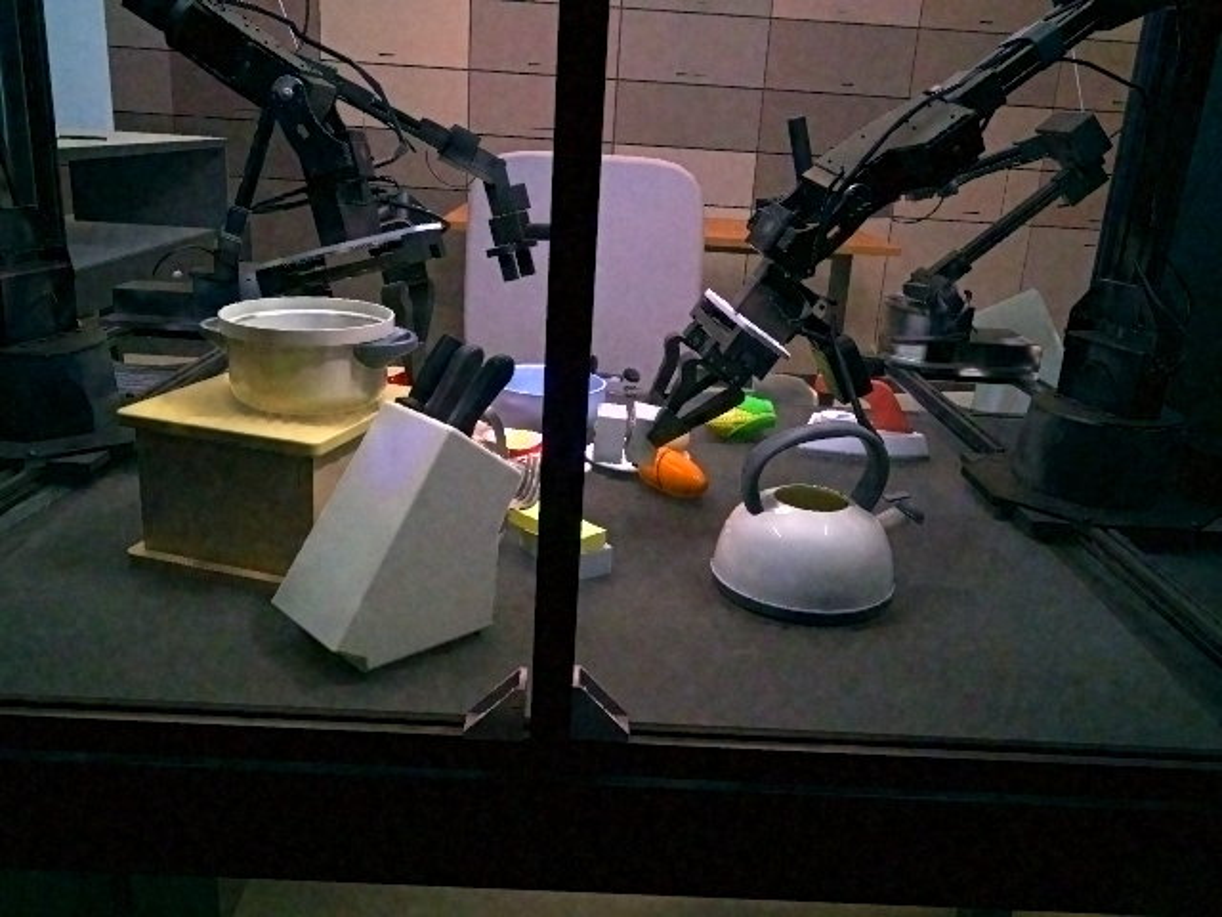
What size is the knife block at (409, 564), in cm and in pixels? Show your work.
Physical size: about 14.2 cm
Opposite edges: (353, 664), (477, 443)
Apparent size = sqrt((477 - 353)^2 + (664 - 443)^2) = 253 px
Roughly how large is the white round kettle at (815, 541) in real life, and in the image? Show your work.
Physical size: about 14.1 cm
Opposite edges: (788, 624), (855, 424)
Apparent size = sqrt((855 - 788)^2 + (624 - 424)^2) = 211 px
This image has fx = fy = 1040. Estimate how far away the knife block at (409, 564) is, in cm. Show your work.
Depth = focal length * physical size / apparent size = 1040 * 14.2 / 253 = 58.4 cm
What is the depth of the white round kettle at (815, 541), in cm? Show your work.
Depth = focal length * physical size / apparent size = 1040 * 14.1 / 211 = 69.5 cm
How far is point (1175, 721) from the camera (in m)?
0.597
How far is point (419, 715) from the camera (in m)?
0.522
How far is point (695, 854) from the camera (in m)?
0.557
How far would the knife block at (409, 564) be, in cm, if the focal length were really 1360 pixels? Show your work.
Depth = focal length * physical size / apparent size = 1360 * 14.2 / 253 = 76.3 cm
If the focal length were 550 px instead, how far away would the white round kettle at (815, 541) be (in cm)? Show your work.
Depth = focal length * physical size / apparent size = 550 * 14.1 / 211 = 36.8 cm
